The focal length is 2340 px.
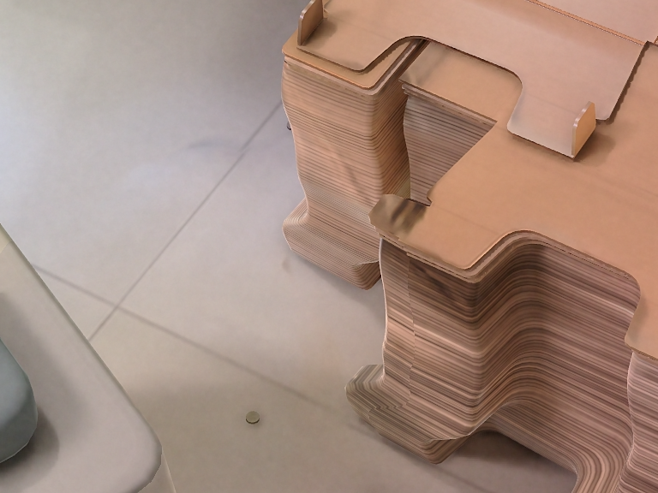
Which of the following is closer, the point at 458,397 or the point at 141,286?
the point at 458,397

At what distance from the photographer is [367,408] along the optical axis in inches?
76.22

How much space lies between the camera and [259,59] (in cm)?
223.9

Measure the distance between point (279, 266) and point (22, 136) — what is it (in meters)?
0.292

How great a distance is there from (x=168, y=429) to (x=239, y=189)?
0.269 metres

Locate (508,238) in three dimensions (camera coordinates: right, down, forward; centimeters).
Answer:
(13.1, -0.6, 171.5)

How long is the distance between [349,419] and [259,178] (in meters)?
0.282

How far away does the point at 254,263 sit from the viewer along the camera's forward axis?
208.2cm

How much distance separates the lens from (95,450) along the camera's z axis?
159.6cm

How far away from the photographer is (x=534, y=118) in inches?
69.87

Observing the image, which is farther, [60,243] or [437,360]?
[60,243]

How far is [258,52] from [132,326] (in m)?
0.342

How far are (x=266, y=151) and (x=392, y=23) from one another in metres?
0.348

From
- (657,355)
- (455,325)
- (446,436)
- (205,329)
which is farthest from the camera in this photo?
(205,329)

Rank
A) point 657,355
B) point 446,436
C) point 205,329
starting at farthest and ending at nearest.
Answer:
point 205,329, point 446,436, point 657,355

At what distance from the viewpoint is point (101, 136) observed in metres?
2.184

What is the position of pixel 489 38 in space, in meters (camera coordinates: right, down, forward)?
(0.126, -0.163, 1.831)

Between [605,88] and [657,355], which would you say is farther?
[605,88]

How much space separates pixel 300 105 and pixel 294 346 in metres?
0.254

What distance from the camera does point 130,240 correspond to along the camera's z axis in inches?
82.81

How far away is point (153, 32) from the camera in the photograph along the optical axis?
2.266 m

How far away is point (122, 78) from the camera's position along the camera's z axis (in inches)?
87.78

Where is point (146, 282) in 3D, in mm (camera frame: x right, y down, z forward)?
(-162, 32, 2072)
